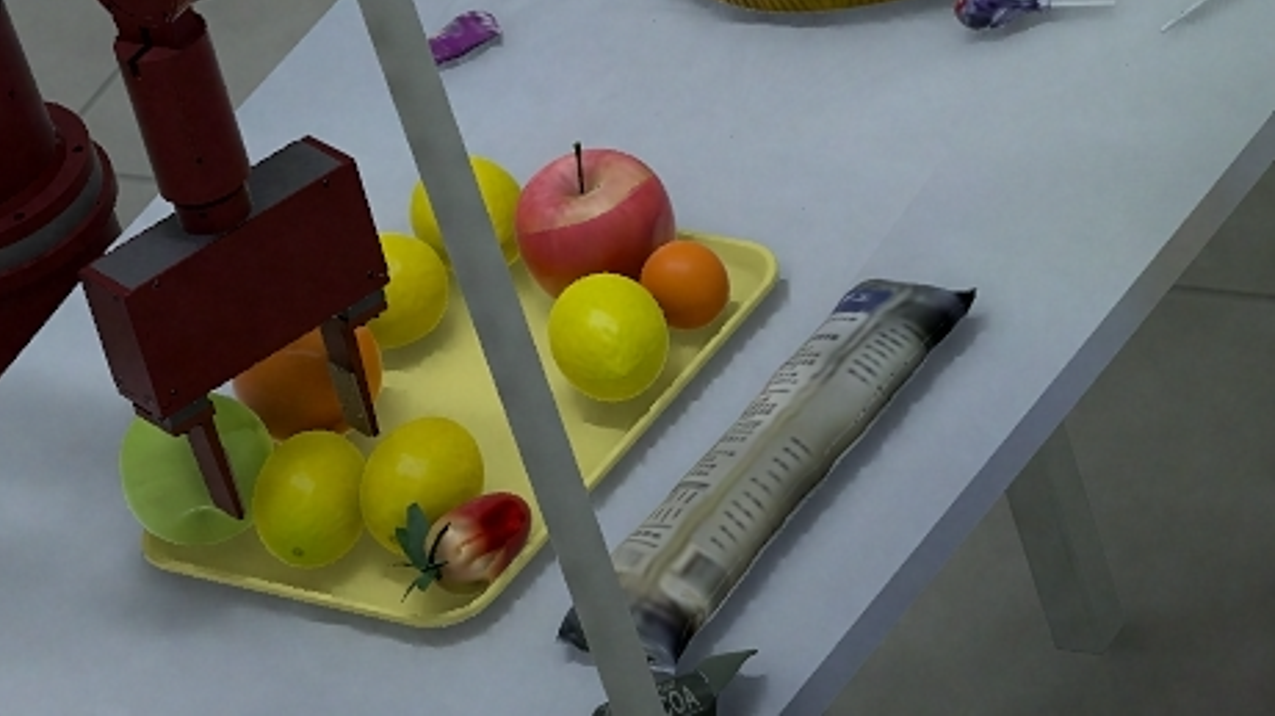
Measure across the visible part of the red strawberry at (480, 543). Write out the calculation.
Real size ≈ 6.0 cm
Edge pixels: (406, 555), (527, 537)
Size in the image = √((527 − 406)² + (555 − 537)²) = 122 px
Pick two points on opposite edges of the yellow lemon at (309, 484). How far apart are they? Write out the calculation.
Real size ≈ 6.9 cm
Edge pixels: (306, 566), (311, 431)
Size in the image = √((311 − 306)² + (566 − 431)²) = 135 px
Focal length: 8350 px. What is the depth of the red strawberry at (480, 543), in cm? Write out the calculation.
Depth = focal length × real size ÷ size in the image = 8350 × 6.0 ÷ 122 = 410.7 cm
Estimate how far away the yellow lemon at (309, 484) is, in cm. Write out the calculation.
Depth = focal length × real size ÷ size in the image = 8350 × 6.9 ÷ 135 = 426.8 cm
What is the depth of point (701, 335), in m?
4.213
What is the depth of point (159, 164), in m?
4.041
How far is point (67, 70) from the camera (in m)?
6.033
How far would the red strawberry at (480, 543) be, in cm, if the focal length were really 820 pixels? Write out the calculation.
Depth = focal length × real size ÷ size in the image = 820 × 6.0 ÷ 122 = 40.3 cm
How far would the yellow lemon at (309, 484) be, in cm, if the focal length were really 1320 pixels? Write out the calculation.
Depth = focal length × real size ÷ size in the image = 1320 × 6.9 ÷ 135 = 67.5 cm
